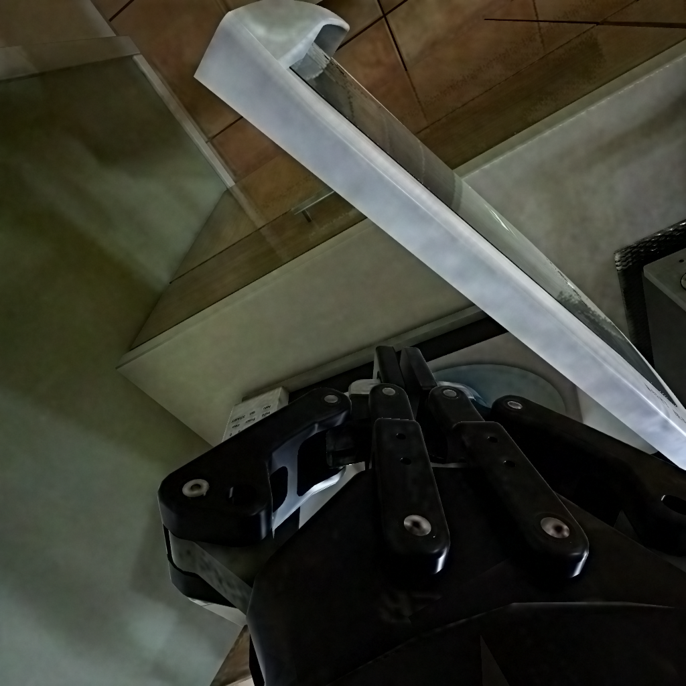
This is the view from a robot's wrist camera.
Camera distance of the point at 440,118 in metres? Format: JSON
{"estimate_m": 0.660}
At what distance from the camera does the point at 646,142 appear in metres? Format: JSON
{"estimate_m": 0.449}
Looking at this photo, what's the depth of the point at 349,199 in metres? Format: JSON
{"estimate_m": 0.176}
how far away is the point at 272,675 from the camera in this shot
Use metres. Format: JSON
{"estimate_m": 0.058}
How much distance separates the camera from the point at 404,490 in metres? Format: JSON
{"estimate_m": 0.082}
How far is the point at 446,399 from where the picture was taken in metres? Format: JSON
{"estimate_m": 0.125}
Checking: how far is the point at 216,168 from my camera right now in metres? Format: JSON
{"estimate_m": 1.288}
